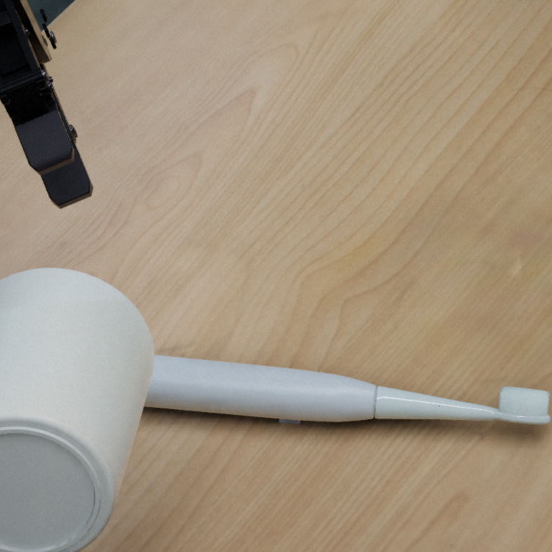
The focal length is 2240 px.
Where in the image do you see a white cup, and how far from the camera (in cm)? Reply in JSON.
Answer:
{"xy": [60, 339], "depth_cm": 80.9}

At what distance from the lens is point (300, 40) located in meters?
1.215

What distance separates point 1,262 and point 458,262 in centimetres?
22.5

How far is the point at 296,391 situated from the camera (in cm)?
102.2

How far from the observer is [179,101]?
1184 millimetres

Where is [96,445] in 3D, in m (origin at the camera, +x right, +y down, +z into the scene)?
(-0.062, 0.059, 0.778)

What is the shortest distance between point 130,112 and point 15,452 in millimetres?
427

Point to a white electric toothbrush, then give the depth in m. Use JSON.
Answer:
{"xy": [204, 384], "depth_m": 1.026}

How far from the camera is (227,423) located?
1.039 m

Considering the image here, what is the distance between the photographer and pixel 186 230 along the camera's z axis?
1121mm

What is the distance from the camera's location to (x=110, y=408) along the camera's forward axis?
2.622 feet

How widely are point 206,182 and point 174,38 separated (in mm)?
111

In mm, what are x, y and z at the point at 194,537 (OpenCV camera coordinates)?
(-36, 116, 996)

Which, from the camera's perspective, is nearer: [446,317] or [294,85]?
[446,317]

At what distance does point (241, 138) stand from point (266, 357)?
148 mm

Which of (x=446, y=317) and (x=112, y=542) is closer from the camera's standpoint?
(x=112, y=542)

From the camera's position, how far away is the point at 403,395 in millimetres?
1025

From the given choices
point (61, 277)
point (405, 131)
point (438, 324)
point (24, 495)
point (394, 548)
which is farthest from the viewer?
point (405, 131)

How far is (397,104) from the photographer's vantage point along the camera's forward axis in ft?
3.871
